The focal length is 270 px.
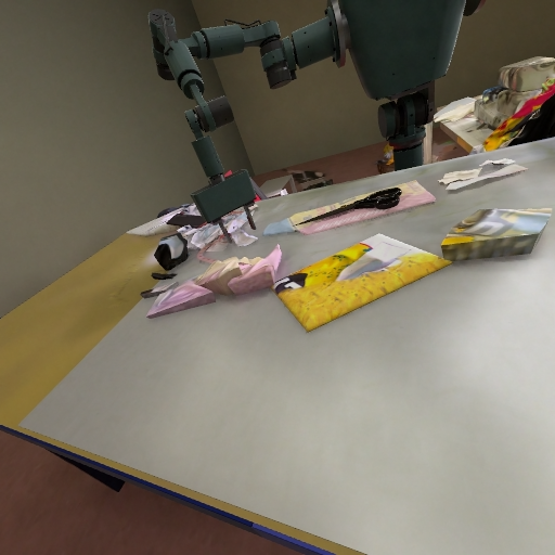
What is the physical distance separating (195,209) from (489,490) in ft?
3.534

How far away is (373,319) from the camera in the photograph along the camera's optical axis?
0.400m

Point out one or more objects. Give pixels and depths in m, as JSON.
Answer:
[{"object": "flat yellow printed rectangle", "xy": [378, 262], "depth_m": 0.487}]

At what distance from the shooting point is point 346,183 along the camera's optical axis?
904 mm

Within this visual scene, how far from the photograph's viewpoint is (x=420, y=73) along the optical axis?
2.700 ft

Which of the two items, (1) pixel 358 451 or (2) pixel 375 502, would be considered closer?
(2) pixel 375 502

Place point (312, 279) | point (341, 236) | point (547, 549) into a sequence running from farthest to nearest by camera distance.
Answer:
point (341, 236), point (312, 279), point (547, 549)

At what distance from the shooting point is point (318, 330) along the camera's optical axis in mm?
418

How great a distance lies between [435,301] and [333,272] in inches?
6.84

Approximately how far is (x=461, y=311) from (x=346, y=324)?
150 mm

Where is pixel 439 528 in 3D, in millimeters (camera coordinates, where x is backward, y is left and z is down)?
(-211, -125, 193)

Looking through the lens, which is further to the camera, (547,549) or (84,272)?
(84,272)

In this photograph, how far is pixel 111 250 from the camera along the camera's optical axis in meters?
1.181

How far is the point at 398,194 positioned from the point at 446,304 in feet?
1.270

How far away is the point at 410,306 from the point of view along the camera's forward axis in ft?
1.305

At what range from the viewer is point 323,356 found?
37.6cm

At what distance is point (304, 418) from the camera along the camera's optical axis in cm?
31.4

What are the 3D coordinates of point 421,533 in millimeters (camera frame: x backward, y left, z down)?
(-212, -111, 198)
